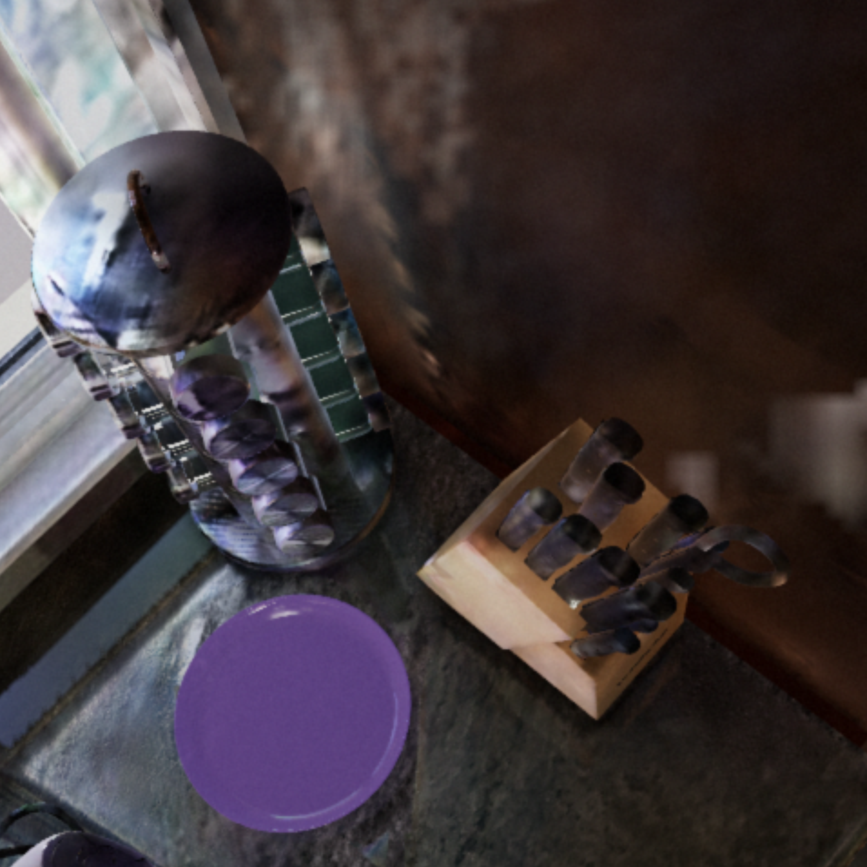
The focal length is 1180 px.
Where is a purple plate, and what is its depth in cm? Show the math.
Location: (307, 690)
Edge pixels: (205, 801), (380, 626)
Size in the image = √((380 - 205)² + (801 - 626)²) = 247 px
Real size ≈ 18.8 cm
Depth = focal length × real size / size in the image = 1180 × 18.8 / 247 = 89.8 cm
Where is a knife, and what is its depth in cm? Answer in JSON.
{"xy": [630, 612], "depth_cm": 63.3}
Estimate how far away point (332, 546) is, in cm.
95.6
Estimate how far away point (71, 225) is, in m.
0.72
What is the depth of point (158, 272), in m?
0.69
